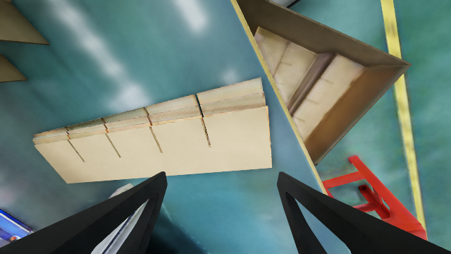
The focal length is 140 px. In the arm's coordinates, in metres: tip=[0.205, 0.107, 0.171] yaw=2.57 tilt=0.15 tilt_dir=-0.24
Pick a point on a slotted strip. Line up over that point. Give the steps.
Slotted strip: pixel (182, 113)
Spot straight below the gripper: (232, 128)
Error right in the image ≈ -0.074 m
Error up in the image ≈ 0.015 m
Image right, in the arm's axes = (cos(yaw), sin(yaw)) = (cos(2.57), sin(2.57)) = (-0.841, 0.541)
Image up, in the arm's axes = (-sin(yaw), cos(yaw)) = (-0.541, -0.841)
Move = error right × image right + error up × image up = -0.074 × (-0.841, 0.541) + 0.015 × (-0.541, -0.841) = (0.054, -0.053) m
New position = tip + move = (0.205, 0.107) + (0.054, -0.053) = (0.259, 0.054) m
Distance to move = √(0.054² + (-0.053)²) = 0.076 m
Lined up before the move (within 0.02 m)? 0.076 ≥ 0.02, so no
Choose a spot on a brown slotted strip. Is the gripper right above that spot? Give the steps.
Brown slotted strip: pixel (237, 140)
Spot straight below the gripper: (232, 128)
Error right in the image ≈ 0.008 m
Error up in the image ≈ -0.018 m
Image right, in the arm's axes = (cos(yaw), sin(yaw)) = (cos(2.57), sin(2.57)) = (-0.841, 0.541)
Image up, in the arm's axes = (-sin(yaw), cos(yaw)) = (-0.541, -0.841)
Move = error right × image right + error up × image up = 0.008 × (-0.841, 0.541) + (-0.018) × (-0.541, -0.841) = (0.003, 0.019) m
New position = tip + move = (0.205, 0.107) + (0.003, 0.019) = (0.208, 0.126) m
Distance to move = √(0.003² + 0.019²) = 0.019 m
Lined up (within 0.02 m)? 0.019 < 0.02, so yes
